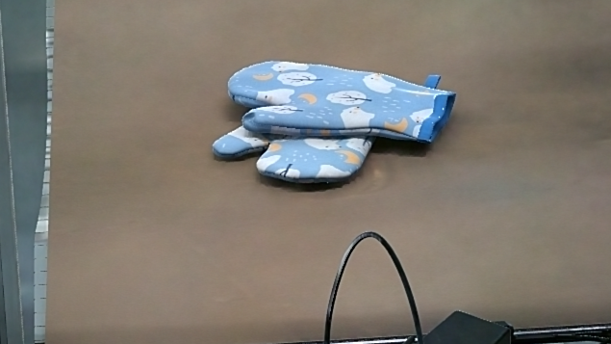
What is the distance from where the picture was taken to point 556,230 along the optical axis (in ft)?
13.959

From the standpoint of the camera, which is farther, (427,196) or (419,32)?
(419,32)

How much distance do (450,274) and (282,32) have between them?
69.0 centimetres

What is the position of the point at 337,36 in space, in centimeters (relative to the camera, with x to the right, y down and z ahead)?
(3.8, -16.4, 475.8)

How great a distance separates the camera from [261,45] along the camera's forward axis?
4.739 m

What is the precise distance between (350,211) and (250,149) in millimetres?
186

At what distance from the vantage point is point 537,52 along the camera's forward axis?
4692mm

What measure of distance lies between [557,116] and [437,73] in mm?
188

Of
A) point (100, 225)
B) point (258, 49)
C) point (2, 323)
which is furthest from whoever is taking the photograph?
point (258, 49)

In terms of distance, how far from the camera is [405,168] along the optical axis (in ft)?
14.474

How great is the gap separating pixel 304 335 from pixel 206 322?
0.108 metres

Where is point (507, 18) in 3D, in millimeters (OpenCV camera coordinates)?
(246, -186, 4788)

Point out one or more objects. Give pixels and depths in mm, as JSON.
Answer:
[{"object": "blue oven mitt", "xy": [299, 103], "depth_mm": 4491}]

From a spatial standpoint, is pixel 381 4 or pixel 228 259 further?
pixel 381 4

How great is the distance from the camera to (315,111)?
446.2cm

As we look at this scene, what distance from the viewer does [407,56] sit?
4.695 m

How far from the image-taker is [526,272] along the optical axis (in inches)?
164.05

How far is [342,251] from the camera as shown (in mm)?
4226
